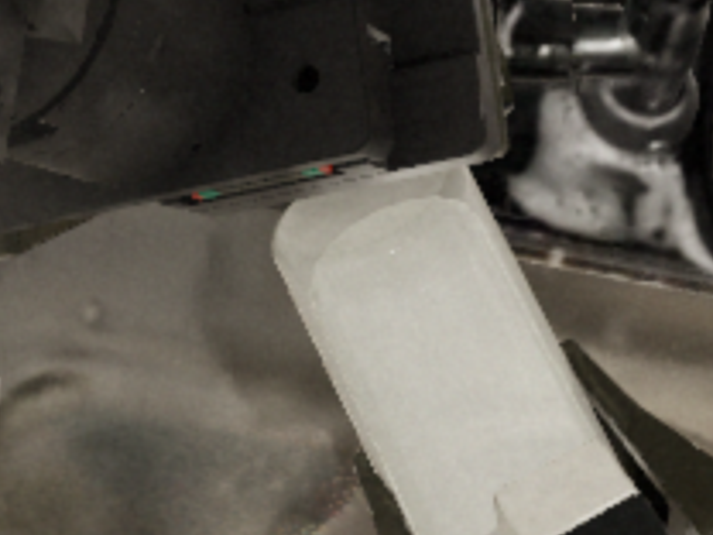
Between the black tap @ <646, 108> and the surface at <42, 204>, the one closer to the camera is the surface at <42, 204>.
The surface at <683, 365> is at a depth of 34 in.
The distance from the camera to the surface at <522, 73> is 30 in.
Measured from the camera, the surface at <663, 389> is 35 in away.
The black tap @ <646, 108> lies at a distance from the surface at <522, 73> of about 2 in.
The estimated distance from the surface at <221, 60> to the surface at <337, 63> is 1 in.
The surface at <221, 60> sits 16 in from the camera.
